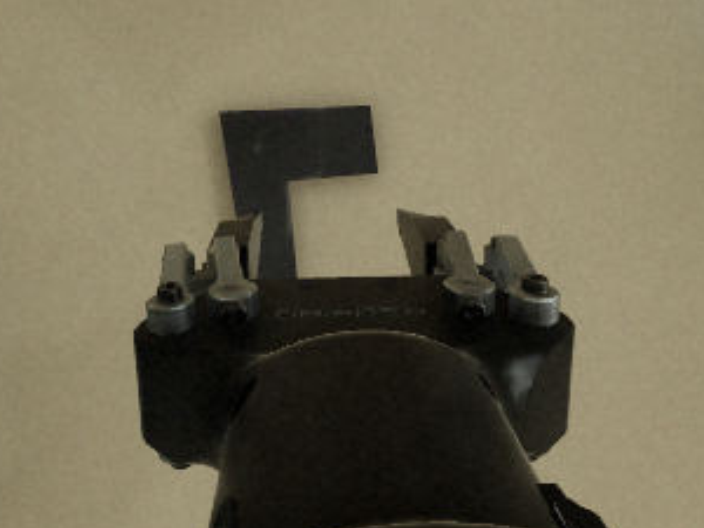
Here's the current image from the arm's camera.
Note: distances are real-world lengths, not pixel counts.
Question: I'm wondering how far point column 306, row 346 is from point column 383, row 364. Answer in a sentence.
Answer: From point column 383, row 364 to point column 306, row 346 it is 1.5 cm.

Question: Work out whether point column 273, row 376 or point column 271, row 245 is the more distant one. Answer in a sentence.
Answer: In this photo, of point column 273, row 376 and point column 271, row 245, the more distant one is point column 271, row 245.

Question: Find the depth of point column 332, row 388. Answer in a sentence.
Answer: As far as I can tell, point column 332, row 388 is 8.4 cm from the camera.

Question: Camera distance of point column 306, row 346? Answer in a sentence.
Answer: Point column 306, row 346 has a depth from the camera of 9.7 cm.

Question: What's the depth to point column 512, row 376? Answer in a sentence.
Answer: Point column 512, row 376 lies at roughly 11.5 cm from the camera.

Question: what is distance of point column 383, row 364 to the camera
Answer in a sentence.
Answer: The distance from the camera to point column 383, row 364 is 8.8 cm.

